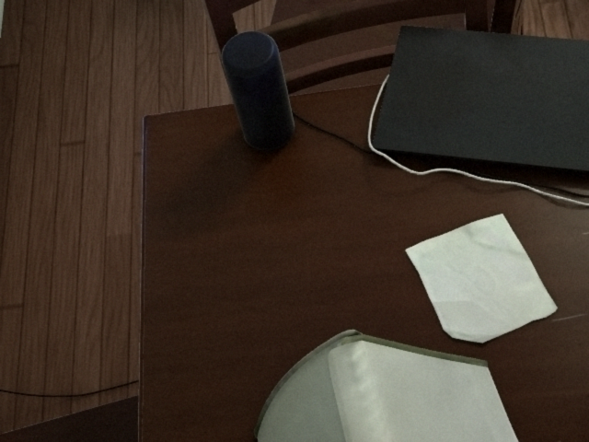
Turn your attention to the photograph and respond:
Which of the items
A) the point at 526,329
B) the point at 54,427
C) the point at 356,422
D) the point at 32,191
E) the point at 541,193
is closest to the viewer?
the point at 356,422

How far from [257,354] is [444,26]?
926mm

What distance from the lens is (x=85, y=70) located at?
9.972ft

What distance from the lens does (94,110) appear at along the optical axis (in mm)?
2965

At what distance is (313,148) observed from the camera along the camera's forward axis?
1.857 meters

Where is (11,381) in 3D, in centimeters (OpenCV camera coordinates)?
(-57.1, 32.4, 259.6)

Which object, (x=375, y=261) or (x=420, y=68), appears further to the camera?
(x=420, y=68)

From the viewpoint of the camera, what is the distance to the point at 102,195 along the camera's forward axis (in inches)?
111.25

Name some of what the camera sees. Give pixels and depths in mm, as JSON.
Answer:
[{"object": "dark cylinder speaker", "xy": [267, 103], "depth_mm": 1776}, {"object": "black laptop", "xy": [456, 113], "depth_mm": 1827}, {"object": "white napkin", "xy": [492, 295], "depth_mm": 1681}]

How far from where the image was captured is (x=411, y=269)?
5.649 feet

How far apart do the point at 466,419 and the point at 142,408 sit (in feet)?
1.425

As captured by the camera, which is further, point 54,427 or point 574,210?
point 54,427

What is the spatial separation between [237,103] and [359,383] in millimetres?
522

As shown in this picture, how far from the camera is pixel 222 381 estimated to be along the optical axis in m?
1.668

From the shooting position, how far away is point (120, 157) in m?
2.878

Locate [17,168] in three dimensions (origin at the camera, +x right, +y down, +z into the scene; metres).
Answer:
(-0.623, -0.119, 2.903)

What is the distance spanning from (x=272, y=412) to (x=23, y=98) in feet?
5.463

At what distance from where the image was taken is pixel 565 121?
5.881 feet
